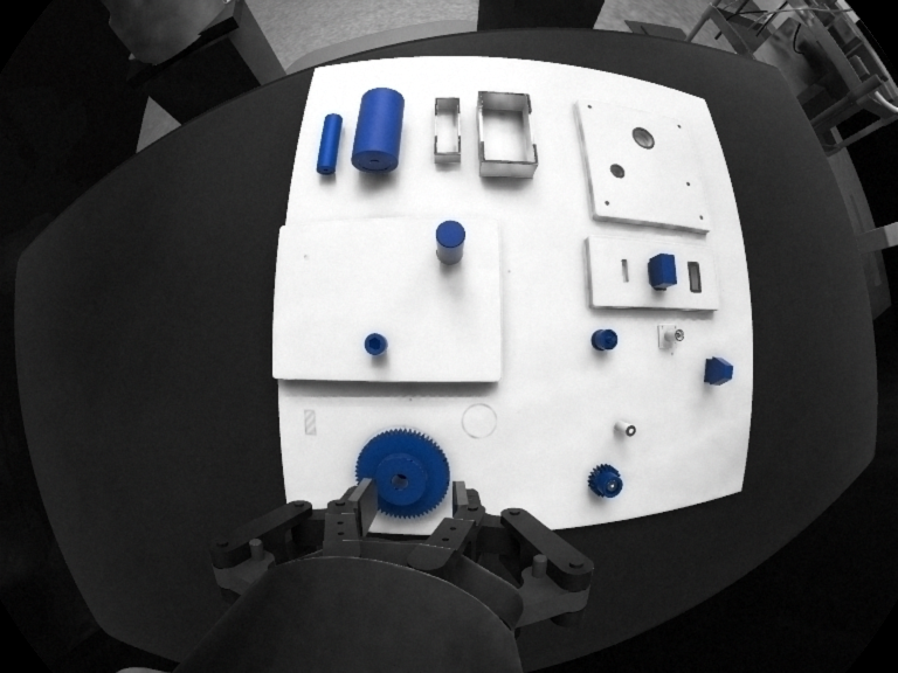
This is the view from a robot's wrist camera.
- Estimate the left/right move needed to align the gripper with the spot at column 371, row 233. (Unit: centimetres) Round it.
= left 3
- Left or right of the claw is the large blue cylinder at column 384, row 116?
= left
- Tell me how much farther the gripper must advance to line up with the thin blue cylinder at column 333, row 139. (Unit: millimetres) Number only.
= 30
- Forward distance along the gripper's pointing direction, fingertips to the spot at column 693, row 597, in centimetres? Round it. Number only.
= 5
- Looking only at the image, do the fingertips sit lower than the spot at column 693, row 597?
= no
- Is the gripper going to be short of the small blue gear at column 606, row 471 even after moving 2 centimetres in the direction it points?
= yes
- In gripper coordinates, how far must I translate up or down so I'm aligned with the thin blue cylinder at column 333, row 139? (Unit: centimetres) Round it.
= up 24
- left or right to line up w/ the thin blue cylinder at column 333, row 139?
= left
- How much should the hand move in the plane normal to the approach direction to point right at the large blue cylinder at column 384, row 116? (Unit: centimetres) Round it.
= left 2; up 24
